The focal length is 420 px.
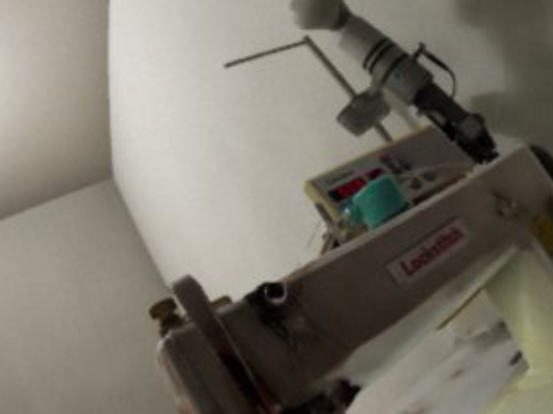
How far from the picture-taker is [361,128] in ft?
1.861

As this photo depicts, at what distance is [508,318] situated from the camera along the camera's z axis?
0.371m

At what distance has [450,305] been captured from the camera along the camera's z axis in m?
0.269

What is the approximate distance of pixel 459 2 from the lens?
1.716ft

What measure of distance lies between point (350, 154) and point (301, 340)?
0.674 m

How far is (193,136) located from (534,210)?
1.314m

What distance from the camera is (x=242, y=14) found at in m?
0.977

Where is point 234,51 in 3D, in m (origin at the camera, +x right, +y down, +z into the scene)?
(-0.112, -0.417, 1.073)

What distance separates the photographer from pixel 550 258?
331 millimetres

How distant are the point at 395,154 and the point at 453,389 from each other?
1.055 feet

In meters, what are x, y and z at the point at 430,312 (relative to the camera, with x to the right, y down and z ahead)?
(0.101, 0.069, 0.256)

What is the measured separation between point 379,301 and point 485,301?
0.547m

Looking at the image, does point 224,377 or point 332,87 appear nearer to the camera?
point 224,377

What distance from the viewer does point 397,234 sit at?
28.4 cm

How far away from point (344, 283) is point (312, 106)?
0.701 m

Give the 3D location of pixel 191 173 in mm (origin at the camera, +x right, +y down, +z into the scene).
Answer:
(-346, -136, 1675)

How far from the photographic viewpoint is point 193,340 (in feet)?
0.679

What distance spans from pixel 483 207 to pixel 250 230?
1.107m

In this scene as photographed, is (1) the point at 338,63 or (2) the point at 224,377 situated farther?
(1) the point at 338,63

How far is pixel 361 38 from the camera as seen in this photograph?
0.523 m
